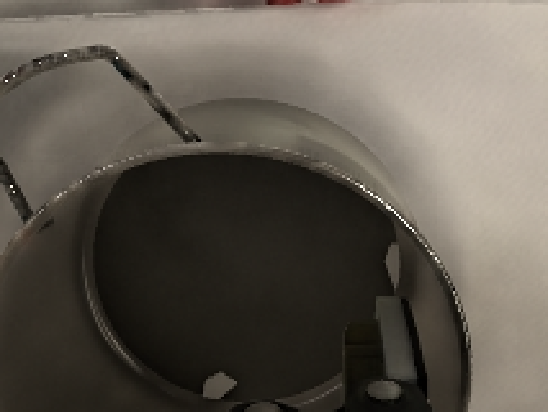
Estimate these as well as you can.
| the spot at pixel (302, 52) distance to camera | 0.189 meters |
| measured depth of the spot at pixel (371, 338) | 0.149 meters |
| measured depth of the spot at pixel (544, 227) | 0.200 meters |
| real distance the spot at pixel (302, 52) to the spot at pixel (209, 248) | 0.056 meters |
